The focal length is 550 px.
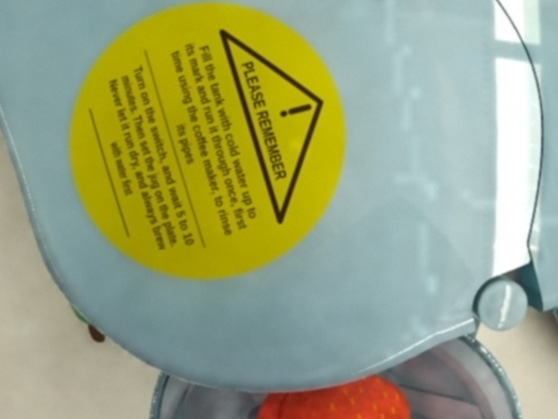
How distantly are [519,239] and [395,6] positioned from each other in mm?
63

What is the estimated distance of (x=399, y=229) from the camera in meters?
0.124

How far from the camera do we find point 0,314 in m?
0.344

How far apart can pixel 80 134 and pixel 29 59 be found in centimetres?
2.5

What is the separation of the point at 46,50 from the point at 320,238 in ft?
0.267

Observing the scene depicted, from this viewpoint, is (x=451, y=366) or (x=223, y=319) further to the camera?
(x=451, y=366)

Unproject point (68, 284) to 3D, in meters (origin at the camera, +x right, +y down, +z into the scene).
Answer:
(-0.052, 0.018, 0.128)

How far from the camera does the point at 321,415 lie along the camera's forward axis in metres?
0.151

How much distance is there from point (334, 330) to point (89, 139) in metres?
0.074

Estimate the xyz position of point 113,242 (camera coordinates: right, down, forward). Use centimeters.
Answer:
(-4.0, 0.8, 12.7)

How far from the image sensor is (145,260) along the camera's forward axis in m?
0.127

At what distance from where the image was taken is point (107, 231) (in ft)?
0.414

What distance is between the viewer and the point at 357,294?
126 millimetres

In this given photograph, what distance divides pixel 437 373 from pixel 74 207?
11.8 cm

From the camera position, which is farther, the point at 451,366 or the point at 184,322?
the point at 451,366

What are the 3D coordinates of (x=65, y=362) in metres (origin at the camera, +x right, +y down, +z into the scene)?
(-0.148, 0.102, 0.346)

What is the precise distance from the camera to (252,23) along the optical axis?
0.396 feet

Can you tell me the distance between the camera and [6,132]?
12.5cm

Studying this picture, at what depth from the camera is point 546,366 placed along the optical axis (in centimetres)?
33.7
